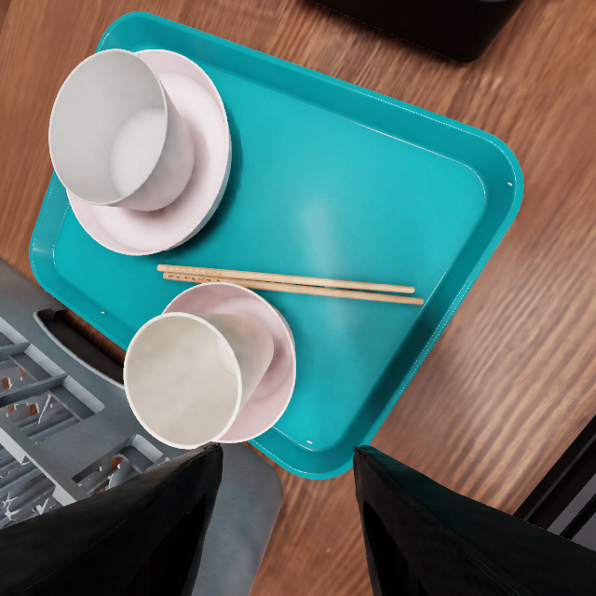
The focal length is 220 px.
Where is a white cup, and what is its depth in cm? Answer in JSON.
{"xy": [193, 396], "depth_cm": 15.8}
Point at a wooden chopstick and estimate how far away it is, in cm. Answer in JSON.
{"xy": [161, 267], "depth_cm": 21.7}
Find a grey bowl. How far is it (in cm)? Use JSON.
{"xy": [133, 119], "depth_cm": 21.6}
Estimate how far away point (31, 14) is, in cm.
26.4
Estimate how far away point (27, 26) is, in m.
0.27
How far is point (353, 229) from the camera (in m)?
0.18
